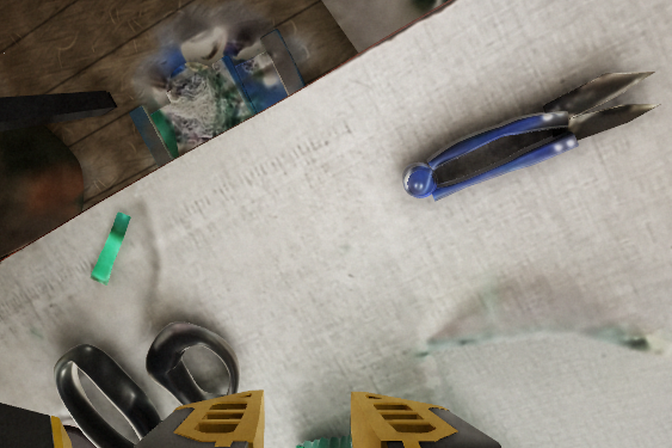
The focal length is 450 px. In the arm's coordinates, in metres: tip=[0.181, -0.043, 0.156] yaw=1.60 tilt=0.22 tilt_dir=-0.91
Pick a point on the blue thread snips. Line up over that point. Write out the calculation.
Blue thread snips: at (567, 122)
Going straight down, the gripper lands at: (329, 300)
Error right in the picture ≈ 0.101 m
Error up in the picture ≈ 0.098 m
Picture right, in the arm's axes = (cos(yaw), sin(yaw)) = (cos(1.60), sin(1.60)) = (-0.029, 1.000)
Picture up, in the arm's axes = (-sin(yaw), cos(yaw)) = (-1.000, -0.029)
Move = error right × picture right + error up × picture up = 0.101 × (-0.029, 1.000) + 0.098 × (-1.000, -0.029) = (-0.101, 0.098) m
New position = tip + move = (0.181, -0.043) + (-0.101, 0.098) = (0.080, 0.055) m
Length of the move = √((-0.101)² + 0.098²) = 0.141 m
Already lined up (within 0.02 m)? 0.141 ≥ 0.02, so no
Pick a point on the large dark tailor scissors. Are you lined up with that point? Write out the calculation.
Large dark tailor scissors: at (86, 419)
Going straight down, the gripper lands at: (329, 300)
Error right in the picture ≈ -0.144 m
Error up in the picture ≈ -0.085 m
Picture right, in the arm's axes = (cos(yaw), sin(yaw)) = (cos(1.60), sin(1.60)) = (-0.029, 1.000)
Picture up, in the arm's axes = (-sin(yaw), cos(yaw)) = (-1.000, -0.029)
Move = error right × picture right + error up × picture up = -0.144 × (-0.029, 1.000) + (-0.085) × (-1.000, -0.029) = (0.089, -0.142) m
New position = tip + move = (0.181, -0.043) + (0.089, -0.142) = (0.270, -0.185) m
Length of the move = √(0.089² + (-0.142)²) = 0.168 m
Lined up (within 0.02 m)? 0.168 ≥ 0.02, so no
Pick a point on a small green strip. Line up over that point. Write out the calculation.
Small green strip: at (119, 231)
Going straight down, the gripper lands at: (329, 300)
Error right in the picture ≈ -0.118 m
Error up in the picture ≈ 0.032 m
Picture right, in the arm's axes = (cos(yaw), sin(yaw)) = (cos(1.60), sin(1.60)) = (-0.029, 1.000)
Picture up, in the arm's axes = (-sin(yaw), cos(yaw)) = (-1.000, -0.029)
Move = error right × picture right + error up × picture up = -0.118 × (-0.029, 1.000) + 0.032 × (-1.000, -0.029) = (-0.029, -0.119) m
New position = tip + move = (0.181, -0.043) + (-0.029, -0.119) = (0.152, -0.162) m
Length of the move = √((-0.029)² + (-0.119)²) = 0.122 m
Already lined up (within 0.02 m)? 0.122 ≥ 0.02, so no
